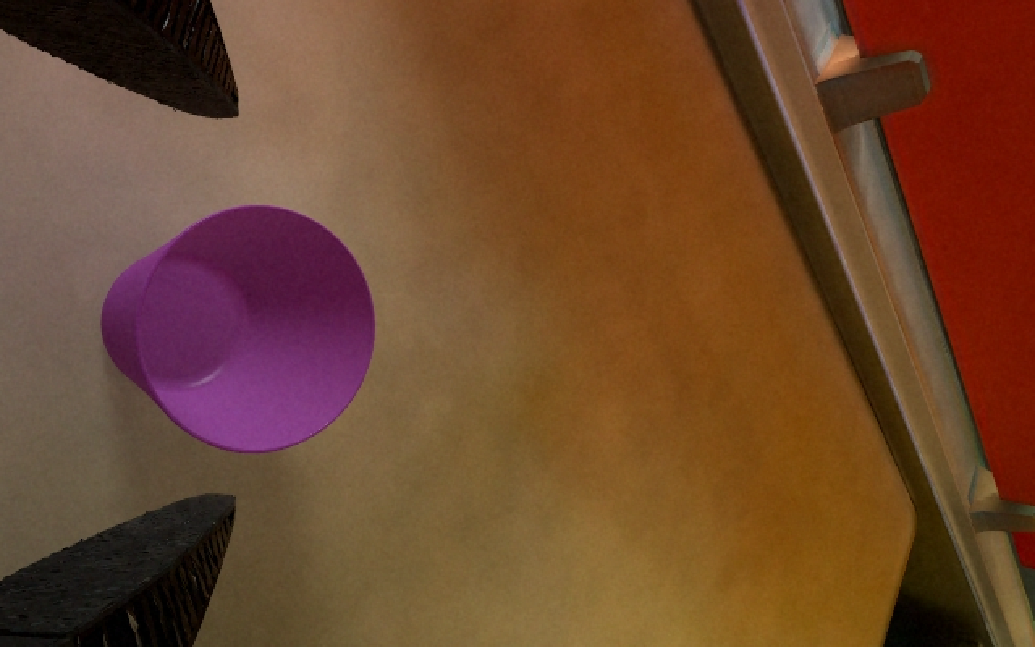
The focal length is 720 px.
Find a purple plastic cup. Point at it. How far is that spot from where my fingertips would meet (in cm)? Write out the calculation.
Where the fingertips would meet: at (255, 307), depth ≈ 20.0 cm
Purple plastic cup: at (241, 288), depth ≈ 30.4 cm
Ahead = object depth − fingertip depth = 30.4 − 20.0 = 10.4 cm
Right of the fingertips ≈ -4.4 cm
Down from the fingertips ≈ -1.0 cm
Total distance = √(ahead² + right² + down²) = √(10.4² + (-4.4)² + (-1.0)²) = 11.3 cm
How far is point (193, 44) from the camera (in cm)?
14.6
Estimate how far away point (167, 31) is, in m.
0.14
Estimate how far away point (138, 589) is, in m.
0.13
